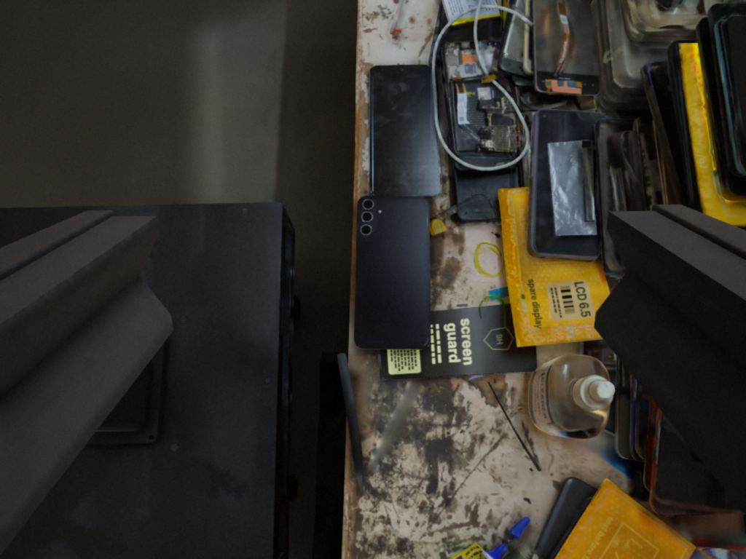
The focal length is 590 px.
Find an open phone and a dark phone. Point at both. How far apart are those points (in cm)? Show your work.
Open phone: pixel (492, 115), depth ≈ 61.7 cm
Dark phone: pixel (405, 298), depth ≈ 57.6 cm
Gap across the image ≈ 21.1 cm
Depth gap = 61.7 − 57.6 = 4.1 cm
Distance = √(gap across the image² + depth gap²) = √(21.1² + 4.1²) = 21.5 cm
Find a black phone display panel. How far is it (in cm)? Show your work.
Location: (411, 130)
Edges: (369, 131), (436, 131)
Size in the image = 436 − 369 = 67 px
Real size ≈ 7.1 cm
Distance = focal length × real size / size in the image = 590 × 7.1 / 67 = 62.5 cm
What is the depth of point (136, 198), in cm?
140.3
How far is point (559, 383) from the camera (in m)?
0.481
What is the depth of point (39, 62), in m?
1.504
